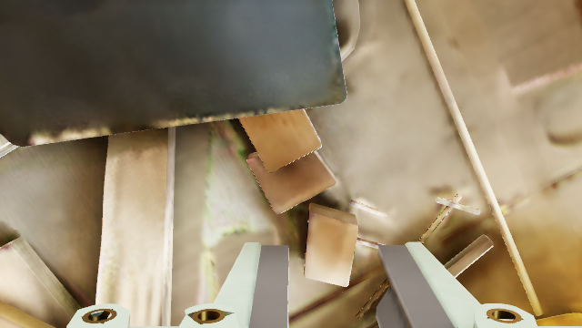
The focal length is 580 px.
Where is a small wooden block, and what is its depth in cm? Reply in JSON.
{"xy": [329, 251], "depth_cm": 16.7}
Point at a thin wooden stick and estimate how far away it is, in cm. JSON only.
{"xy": [435, 63], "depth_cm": 16.8}
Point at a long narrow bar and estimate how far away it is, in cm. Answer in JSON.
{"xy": [460, 262], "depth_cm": 17.3}
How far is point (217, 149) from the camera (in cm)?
17.5
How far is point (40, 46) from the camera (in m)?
0.153
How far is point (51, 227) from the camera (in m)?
0.179
